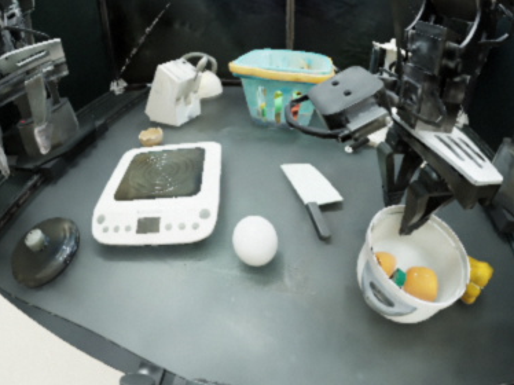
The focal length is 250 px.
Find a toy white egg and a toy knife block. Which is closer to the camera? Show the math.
Toy white egg: pixel (259, 250), depth ≈ 22.3 cm
Toy knife block: pixel (165, 84), depth ≈ 43.3 cm
Compare the depths: 22.3 < 43.3
Answer: toy white egg
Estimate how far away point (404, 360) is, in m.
0.164
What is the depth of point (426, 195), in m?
0.159
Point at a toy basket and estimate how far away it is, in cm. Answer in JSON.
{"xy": [292, 80], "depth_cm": 35.9}
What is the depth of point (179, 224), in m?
0.259
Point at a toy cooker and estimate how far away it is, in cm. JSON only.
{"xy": [150, 198], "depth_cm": 28.1}
